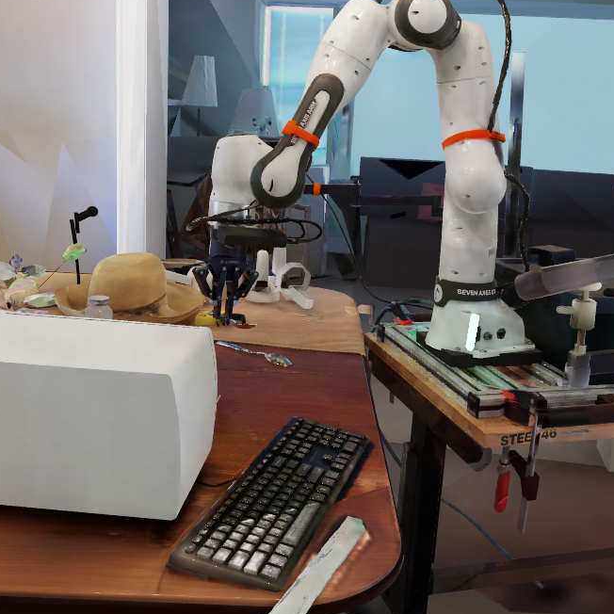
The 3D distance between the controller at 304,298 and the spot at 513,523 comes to 3.8ft.
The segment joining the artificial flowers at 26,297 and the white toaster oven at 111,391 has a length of 3.6ft.
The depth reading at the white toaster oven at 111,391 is 3.2ft.
